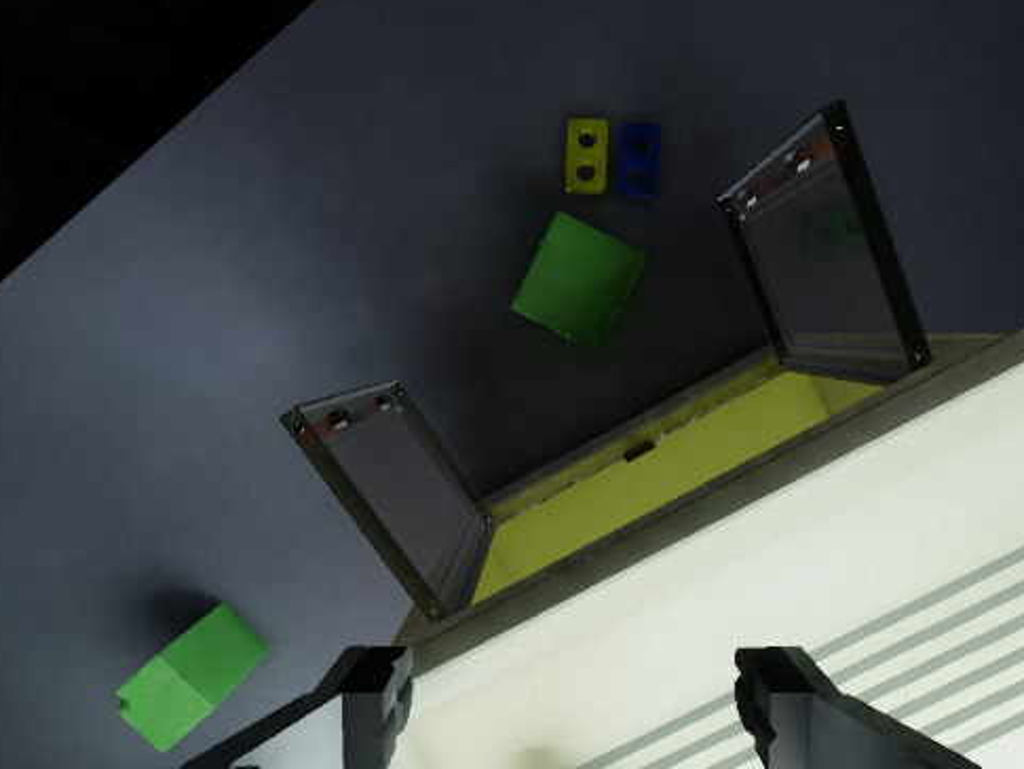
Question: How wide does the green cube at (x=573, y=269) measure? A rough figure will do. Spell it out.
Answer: Two inches.

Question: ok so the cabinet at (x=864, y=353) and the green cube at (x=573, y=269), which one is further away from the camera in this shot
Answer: The green cube.

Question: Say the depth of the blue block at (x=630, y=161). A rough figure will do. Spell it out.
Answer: Eleven inches.

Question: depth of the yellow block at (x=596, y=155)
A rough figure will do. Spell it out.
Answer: Eleven inches.

